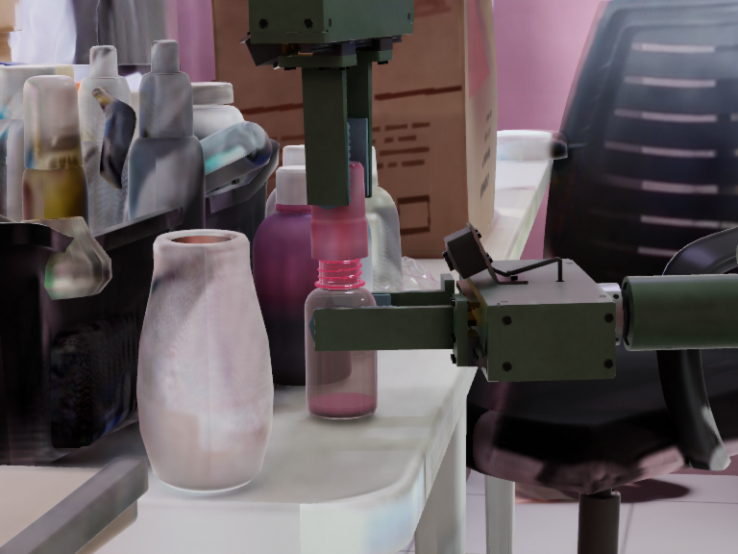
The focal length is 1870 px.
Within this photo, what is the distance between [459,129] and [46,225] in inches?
28.78

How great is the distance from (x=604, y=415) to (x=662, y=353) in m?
0.095

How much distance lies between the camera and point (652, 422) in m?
2.105

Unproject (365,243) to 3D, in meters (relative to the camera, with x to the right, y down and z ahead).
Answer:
(-0.002, -0.019, 1.072)

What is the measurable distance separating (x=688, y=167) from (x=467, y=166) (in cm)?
91.0

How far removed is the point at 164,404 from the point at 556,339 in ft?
0.735

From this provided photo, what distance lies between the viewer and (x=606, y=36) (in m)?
2.601

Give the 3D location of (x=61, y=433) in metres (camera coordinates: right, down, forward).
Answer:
(-0.165, 0.083, 0.997)

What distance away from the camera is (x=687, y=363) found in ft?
6.796

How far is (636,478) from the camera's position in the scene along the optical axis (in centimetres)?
210.1

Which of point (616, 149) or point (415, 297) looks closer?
point (415, 297)

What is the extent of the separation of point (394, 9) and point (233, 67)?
2.020 ft

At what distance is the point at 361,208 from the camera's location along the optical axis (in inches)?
42.07

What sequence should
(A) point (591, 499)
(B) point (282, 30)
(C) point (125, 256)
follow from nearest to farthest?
(B) point (282, 30) < (C) point (125, 256) < (A) point (591, 499)

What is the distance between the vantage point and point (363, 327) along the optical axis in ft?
3.473

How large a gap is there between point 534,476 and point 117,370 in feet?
3.647

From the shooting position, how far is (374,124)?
167.8cm

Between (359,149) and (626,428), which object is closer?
(359,149)

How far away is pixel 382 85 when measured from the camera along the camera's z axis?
65.78 inches

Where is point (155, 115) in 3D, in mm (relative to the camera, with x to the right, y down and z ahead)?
(-126, -95, 1103)

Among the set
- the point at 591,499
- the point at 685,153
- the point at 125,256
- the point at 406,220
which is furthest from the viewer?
the point at 685,153

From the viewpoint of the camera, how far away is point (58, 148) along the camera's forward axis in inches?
42.84

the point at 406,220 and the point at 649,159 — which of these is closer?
the point at 406,220
